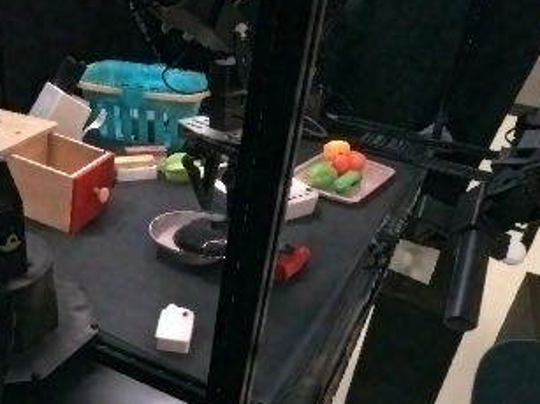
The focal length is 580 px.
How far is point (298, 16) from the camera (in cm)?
20.7
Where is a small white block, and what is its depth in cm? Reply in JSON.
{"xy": [178, 320], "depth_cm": 65.3}
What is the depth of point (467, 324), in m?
0.508
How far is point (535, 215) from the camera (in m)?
0.516
